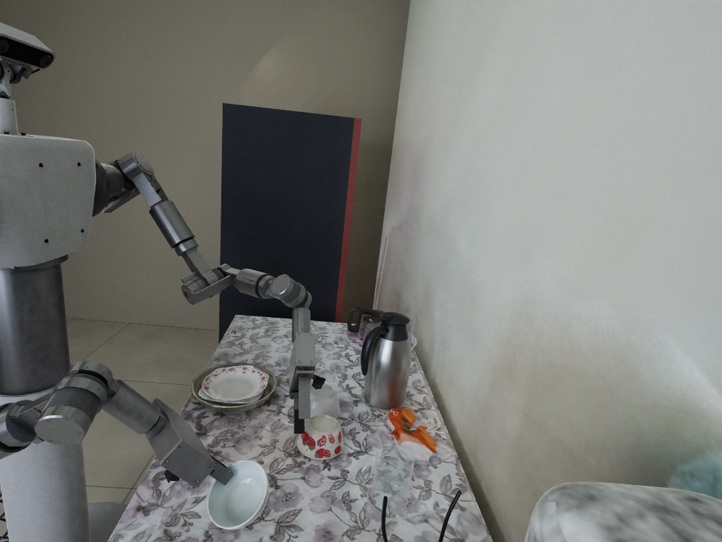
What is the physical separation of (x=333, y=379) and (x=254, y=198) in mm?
872

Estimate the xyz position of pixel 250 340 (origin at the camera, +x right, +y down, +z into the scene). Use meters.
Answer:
(-0.414, 0.258, 1.502)

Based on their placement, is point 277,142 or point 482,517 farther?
point 277,142

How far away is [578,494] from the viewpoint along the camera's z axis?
13.50 inches

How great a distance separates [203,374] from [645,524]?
1.118 meters

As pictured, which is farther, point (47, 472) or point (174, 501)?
point (47, 472)

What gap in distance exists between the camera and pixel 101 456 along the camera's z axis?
6.031ft

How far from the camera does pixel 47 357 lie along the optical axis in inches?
33.37

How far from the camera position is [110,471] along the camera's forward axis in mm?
1764

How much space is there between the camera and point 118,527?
2.397 feet

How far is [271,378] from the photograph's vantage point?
1.219 meters

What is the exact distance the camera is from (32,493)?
0.890 metres

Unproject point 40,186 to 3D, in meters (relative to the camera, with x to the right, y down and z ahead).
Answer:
(-0.586, -0.154, 0.732)

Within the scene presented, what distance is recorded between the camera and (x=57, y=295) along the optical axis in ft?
2.791

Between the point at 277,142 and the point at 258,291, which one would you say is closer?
the point at 258,291

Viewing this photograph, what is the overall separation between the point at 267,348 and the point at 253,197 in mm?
671

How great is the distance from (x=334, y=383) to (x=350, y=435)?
25.1 centimetres
